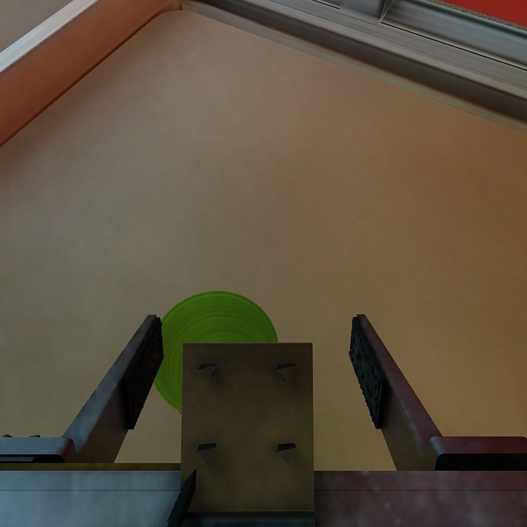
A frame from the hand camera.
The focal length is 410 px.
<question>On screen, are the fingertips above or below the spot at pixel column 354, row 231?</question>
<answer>In the picture, the fingertips are below the spot at pixel column 354, row 231.</answer>
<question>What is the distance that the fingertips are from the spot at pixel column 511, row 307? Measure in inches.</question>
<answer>It's 11.7 in.</answer>
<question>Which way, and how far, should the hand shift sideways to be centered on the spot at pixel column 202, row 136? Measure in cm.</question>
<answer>Probably 6.9 cm left.</answer>
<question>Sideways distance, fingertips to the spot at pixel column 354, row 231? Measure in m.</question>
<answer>0.096 m right to line up with the spot at pixel column 354, row 231.</answer>
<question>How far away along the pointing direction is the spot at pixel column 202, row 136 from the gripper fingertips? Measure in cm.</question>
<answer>That'd be 33.2 cm.</answer>
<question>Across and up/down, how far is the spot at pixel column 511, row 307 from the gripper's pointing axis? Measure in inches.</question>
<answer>The in-plane displacement from the gripper axis to the spot at pixel column 511, row 307 amounts to 9.2 in right and 2.6 in down.</answer>
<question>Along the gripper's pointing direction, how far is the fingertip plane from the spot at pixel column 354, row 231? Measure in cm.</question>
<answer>About 23.4 cm.</answer>
